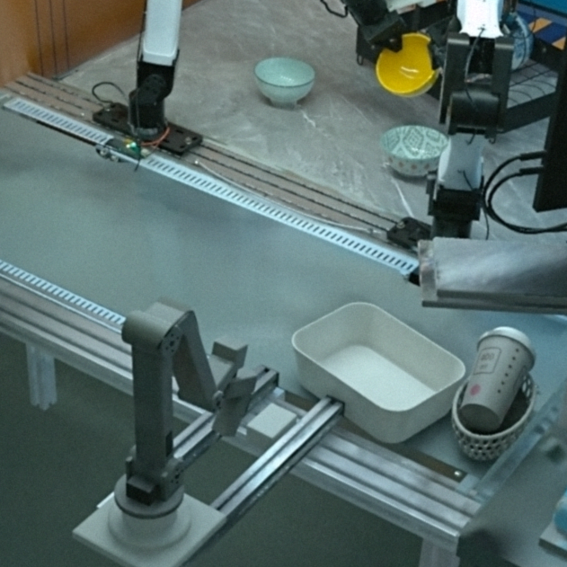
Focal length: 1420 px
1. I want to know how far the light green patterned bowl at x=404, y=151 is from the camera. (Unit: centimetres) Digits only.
250
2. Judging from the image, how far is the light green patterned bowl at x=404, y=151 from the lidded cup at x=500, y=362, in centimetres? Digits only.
72
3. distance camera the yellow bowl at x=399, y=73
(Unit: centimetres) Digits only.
250
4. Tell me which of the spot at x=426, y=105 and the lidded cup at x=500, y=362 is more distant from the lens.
spot at x=426, y=105
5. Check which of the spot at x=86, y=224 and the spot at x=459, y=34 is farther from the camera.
spot at x=86, y=224
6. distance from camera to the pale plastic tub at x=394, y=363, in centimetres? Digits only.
203
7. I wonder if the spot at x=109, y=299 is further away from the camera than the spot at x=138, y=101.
No
